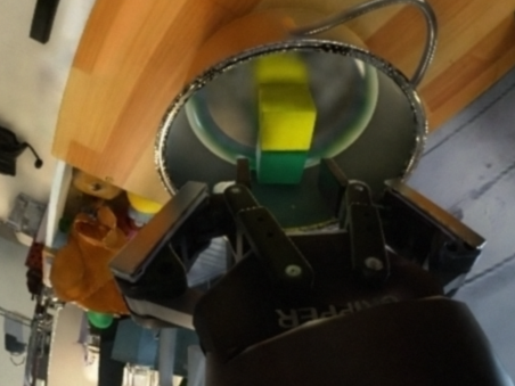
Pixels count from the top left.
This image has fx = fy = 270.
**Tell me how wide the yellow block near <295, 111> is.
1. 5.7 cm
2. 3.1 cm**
2.

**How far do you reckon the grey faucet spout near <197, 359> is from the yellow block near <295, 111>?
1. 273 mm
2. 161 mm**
1.

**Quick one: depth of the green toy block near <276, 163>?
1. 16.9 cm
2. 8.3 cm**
1.

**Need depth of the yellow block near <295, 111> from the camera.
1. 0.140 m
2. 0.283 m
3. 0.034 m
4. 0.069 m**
1.

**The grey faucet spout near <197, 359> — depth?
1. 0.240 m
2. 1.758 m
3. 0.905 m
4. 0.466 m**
1.

